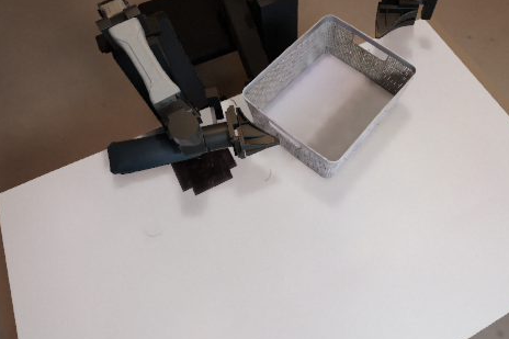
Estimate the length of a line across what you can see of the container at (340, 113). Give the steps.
Actual size: about 29.2 cm
Edges: (284, 51), (374, 129)
Apparent size = sqrt((374 - 284)^2 + (129 - 51)^2) = 119 px
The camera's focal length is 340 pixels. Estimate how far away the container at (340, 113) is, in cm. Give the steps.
Depth = focal length * actual size / apparent size = 340 * 29.2 / 119 = 83.4 cm
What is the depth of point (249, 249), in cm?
75.7
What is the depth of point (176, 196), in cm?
80.5
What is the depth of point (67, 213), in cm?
78.9
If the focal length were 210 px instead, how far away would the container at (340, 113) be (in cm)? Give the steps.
Depth = focal length * actual size / apparent size = 210 * 29.2 / 119 = 51.5 cm
